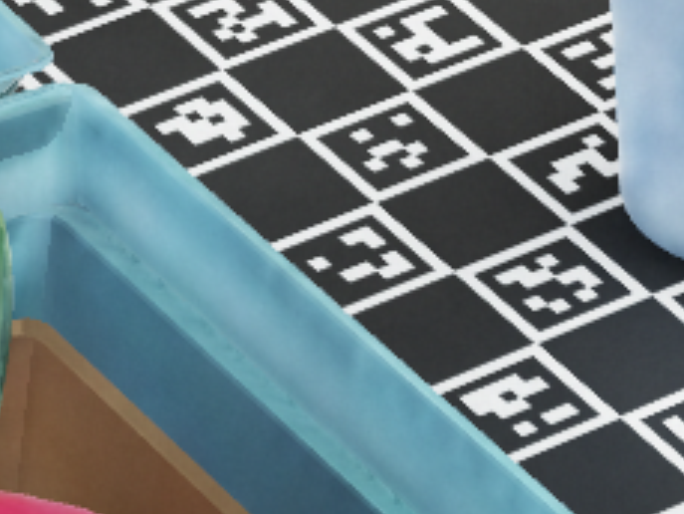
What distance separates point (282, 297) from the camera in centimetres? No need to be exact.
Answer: 70 cm
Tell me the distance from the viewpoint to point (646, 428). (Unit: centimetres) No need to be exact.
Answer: 88 cm
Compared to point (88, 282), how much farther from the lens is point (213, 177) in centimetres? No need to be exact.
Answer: 21 cm
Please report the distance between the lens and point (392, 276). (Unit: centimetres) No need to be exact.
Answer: 91 cm
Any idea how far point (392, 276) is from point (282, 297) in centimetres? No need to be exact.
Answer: 21 cm
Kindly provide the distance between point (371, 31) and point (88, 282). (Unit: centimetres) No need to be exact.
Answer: 24 cm
